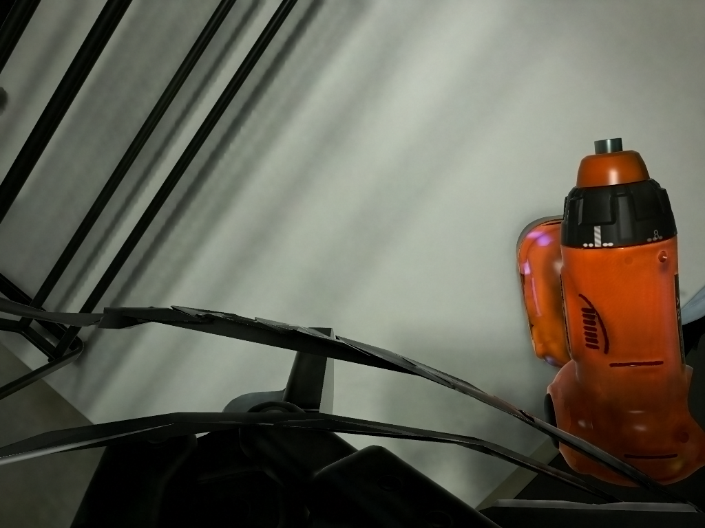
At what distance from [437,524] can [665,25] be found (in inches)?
20.31

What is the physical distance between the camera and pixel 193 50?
510mm

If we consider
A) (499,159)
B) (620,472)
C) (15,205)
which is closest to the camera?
(620,472)

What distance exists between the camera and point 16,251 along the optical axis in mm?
623

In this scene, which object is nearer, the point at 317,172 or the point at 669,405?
the point at 669,405

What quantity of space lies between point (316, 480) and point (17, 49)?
2.032 ft

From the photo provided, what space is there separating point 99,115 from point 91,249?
0.124 m

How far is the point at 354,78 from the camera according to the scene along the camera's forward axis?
0.540 metres

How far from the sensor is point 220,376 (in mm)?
607

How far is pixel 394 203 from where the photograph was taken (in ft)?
1.809

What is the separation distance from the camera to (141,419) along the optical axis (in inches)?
3.65

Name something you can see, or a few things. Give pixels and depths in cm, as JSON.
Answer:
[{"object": "black rack", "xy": [76, 80], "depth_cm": 32.3}]

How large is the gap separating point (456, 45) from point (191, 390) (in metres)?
0.391

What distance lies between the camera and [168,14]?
21.96 inches

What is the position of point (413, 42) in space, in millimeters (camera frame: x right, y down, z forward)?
(49, -180, 527)

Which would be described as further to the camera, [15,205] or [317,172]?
[15,205]

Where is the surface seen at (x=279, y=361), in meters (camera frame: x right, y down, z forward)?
(-0.067, 0.090, 0.595)

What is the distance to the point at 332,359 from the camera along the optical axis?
151 mm
